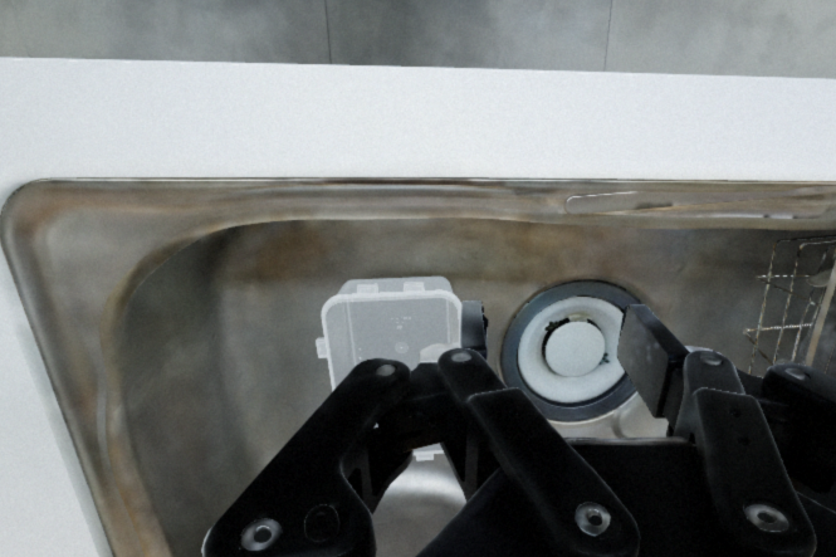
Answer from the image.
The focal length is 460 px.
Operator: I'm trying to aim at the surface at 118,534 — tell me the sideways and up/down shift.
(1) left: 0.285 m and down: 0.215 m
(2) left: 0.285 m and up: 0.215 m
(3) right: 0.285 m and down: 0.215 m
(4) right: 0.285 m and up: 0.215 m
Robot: 1
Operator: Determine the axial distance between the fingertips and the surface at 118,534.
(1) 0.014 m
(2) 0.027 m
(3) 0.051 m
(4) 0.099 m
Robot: 4
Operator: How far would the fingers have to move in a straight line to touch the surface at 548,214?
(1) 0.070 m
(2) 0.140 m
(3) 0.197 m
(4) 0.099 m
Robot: 2
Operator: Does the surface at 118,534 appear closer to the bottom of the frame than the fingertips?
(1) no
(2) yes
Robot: 2
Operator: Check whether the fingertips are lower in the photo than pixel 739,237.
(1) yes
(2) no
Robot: 1
